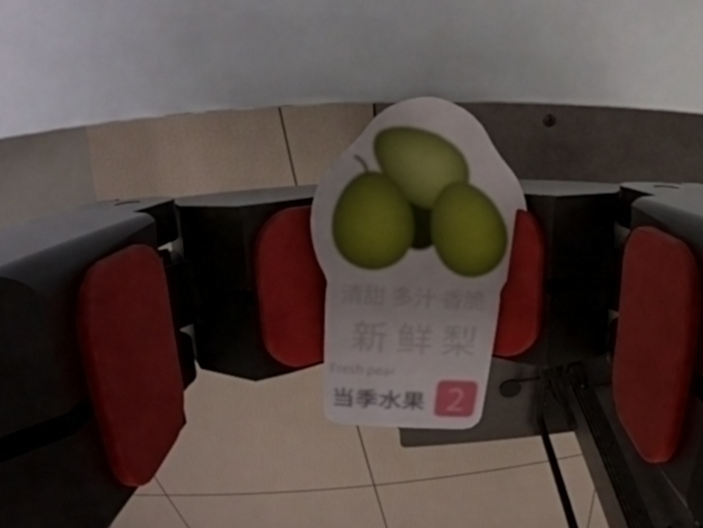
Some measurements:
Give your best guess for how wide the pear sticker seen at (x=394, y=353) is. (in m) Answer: about 0.040m
